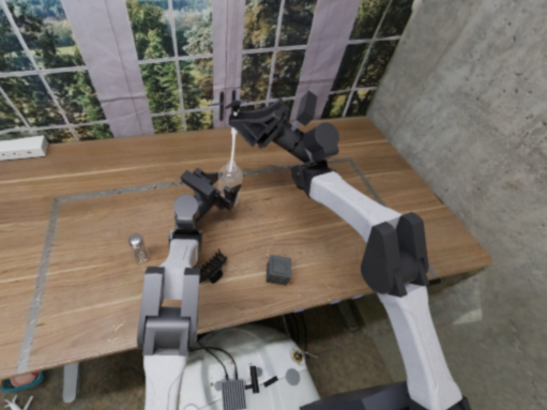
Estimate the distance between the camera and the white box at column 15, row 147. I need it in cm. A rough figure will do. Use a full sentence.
The white box at column 15, row 147 is at a depth of 77 cm.
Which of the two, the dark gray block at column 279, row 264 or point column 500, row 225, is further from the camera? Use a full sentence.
Comparing point column 500, row 225 and the dark gray block at column 279, row 264, the more distant object is point column 500, row 225.
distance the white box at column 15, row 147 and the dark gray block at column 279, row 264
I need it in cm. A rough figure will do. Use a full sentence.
The direct distance between the white box at column 15, row 147 and the dark gray block at column 279, row 264 works out to 92 cm.
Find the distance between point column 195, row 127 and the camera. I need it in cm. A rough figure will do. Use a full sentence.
Point column 195, row 127 appears at a camera distance of 105 cm.
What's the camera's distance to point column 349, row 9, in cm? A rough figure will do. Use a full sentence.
The depth of point column 349, row 9 is 92 cm.
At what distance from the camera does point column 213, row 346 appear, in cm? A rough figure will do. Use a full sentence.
The camera sees point column 213, row 346 at a depth of 109 cm.
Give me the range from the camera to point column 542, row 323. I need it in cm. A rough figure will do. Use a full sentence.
Measured from the camera, point column 542, row 323 is 90 cm away.
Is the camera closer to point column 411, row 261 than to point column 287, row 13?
Yes
